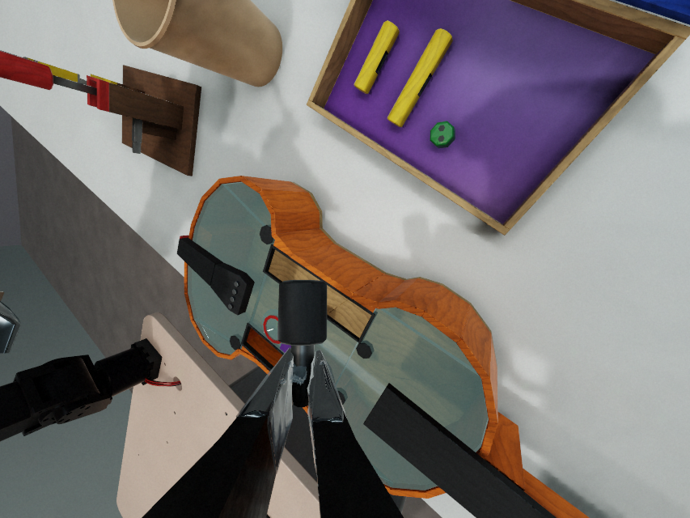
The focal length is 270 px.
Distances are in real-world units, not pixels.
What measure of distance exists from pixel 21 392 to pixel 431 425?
48.4cm

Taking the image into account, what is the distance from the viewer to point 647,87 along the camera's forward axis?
13.4cm

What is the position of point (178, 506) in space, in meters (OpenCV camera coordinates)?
(-0.031, 0.045, 0.049)

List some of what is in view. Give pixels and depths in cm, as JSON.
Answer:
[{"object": "black flared handle", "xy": [236, 284], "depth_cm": 19.6}, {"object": "black handled metal pin", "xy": [295, 313], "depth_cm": 9.0}, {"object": "wooden tool stand", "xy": [164, 104], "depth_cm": 27.4}, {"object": "long yellow bar", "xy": [411, 90], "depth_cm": 16.9}]

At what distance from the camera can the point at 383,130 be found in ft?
0.630

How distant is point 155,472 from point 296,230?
0.690m

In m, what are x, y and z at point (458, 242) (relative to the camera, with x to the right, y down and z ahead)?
(0.078, -0.011, 0.187)

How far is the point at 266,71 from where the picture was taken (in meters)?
0.225

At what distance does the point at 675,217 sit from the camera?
0.137 metres

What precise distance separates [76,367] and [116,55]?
426mm

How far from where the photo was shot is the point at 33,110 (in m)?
0.508

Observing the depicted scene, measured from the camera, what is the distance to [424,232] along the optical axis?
0.197 meters

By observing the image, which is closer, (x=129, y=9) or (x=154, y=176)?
(x=129, y=9)

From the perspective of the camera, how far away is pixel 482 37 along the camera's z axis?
156mm

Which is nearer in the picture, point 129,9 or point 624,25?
point 624,25

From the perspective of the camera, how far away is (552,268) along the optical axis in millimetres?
164

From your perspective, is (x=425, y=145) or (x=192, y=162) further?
(x=192, y=162)

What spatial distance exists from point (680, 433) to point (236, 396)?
0.437m
